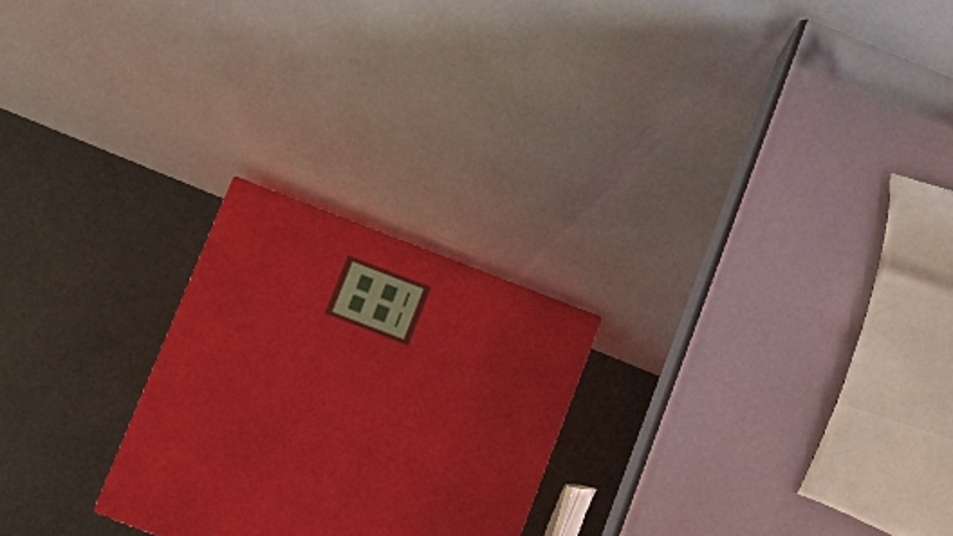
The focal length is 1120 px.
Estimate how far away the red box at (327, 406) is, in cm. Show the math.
Real size ≈ 30.9 cm
Endpoints: (162, 343), (537, 487)
Apparent size = √((537 − 162)² + (487 − 343)²) = 402 px
Distance from the camera = focal length × real size ÷ apparent size = 1120 × 30.9 ÷ 402 = 86.1 cm
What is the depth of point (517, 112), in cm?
52.5
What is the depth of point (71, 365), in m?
1.042
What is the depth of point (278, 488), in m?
0.858
